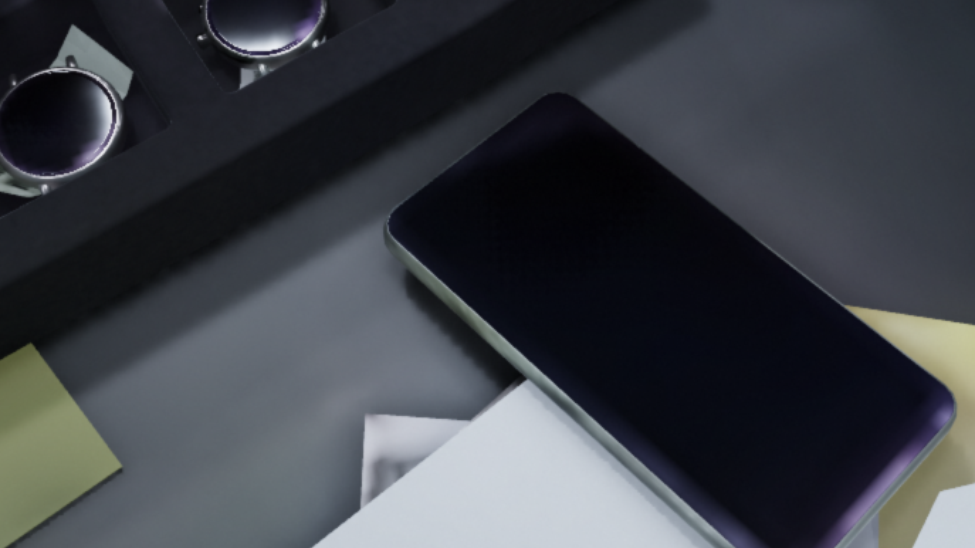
the black phone at x=808, y=440 longest visible dimension ... 0.163 m
d(the black phone at x=808, y=440, the watch at x=88, y=111) ... 0.238 m
